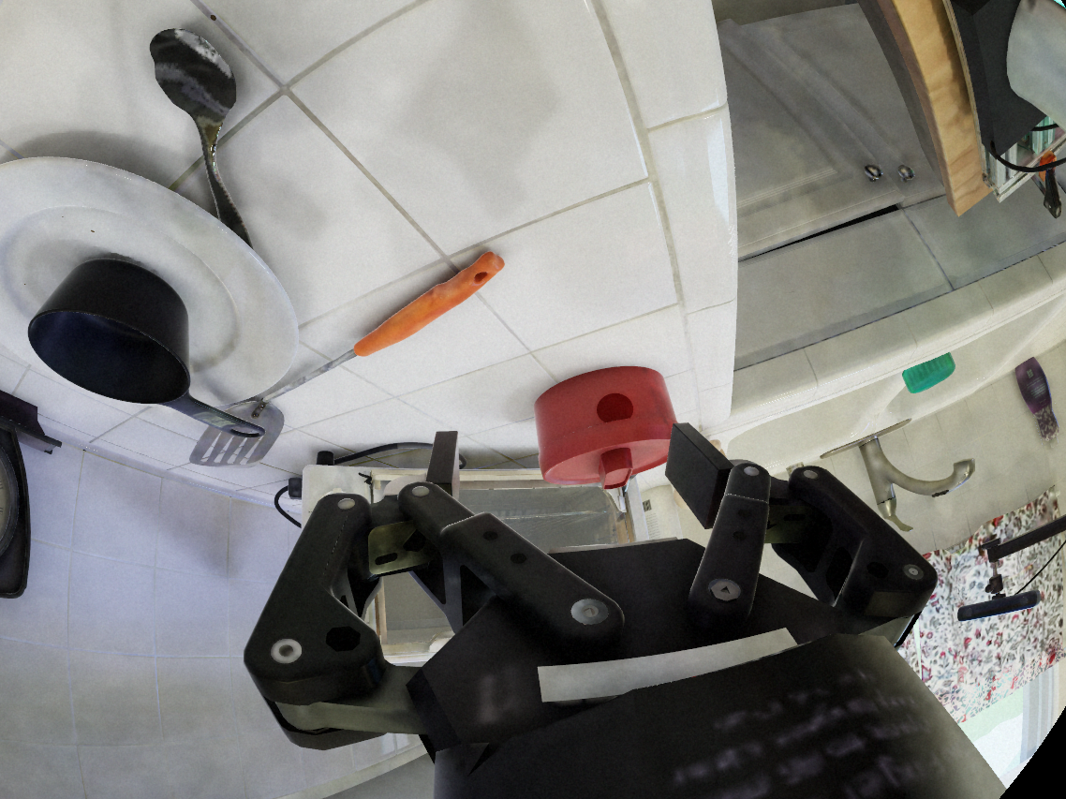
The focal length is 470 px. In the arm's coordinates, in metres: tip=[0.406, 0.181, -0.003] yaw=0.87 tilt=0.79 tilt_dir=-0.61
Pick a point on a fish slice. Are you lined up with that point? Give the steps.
Fish slice: pixel (429, 309)
Where the gripper would land if lowered vertically: (524, 244)
Gap right in the picture ≈ -0.048 m
Gap up in the picture ≈ -0.026 m
Picture right, in the arm's axes = (cos(yaw), sin(yaw)) = (cos(0.87), sin(0.87)) = (0.645, 0.764)
Picture up, in the arm's axes = (-sin(yaw), cos(yaw)) = (-0.764, 0.645)
Move = gap right × picture right + gap up × picture up = -0.048 × (0.645, 0.764) + (-0.026) × (-0.764, 0.645) = (-0.011, -0.053) m
New position = tip + move = (0.406, 0.181) + (-0.011, -0.053) = (0.395, 0.128) m
Length of the move = √((-0.011)² + (-0.053)²) = 0.054 m
Lined up (within 0.02 m)? 0.054 ≥ 0.02, so no
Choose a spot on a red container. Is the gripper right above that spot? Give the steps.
Red container: pixel (575, 440)
Where the gripper would land if lowered vertically: (524, 244)
Gap right in the picture ≈ 0.041 m
Gap up in the picture ≈ -0.149 m
Picture right, in the arm's axes = (cos(yaw), sin(yaw)) = (cos(0.87), sin(0.87)) = (0.645, 0.764)
Picture up, in the arm's axes = (-sin(yaw), cos(yaw)) = (-0.764, 0.645)
Move = gap right × picture right + gap up × picture up = 0.041 × (0.645, 0.764) + (-0.149) × (-0.764, 0.645) = (0.140, -0.065) m
New position = tip + move = (0.406, 0.181) + (0.140, -0.065) = (0.546, 0.116) m
Length of the move = √(0.140² + (-0.065)²) = 0.154 m
Lined up (within 0.02 m)? 0.154 ≥ 0.02, so no
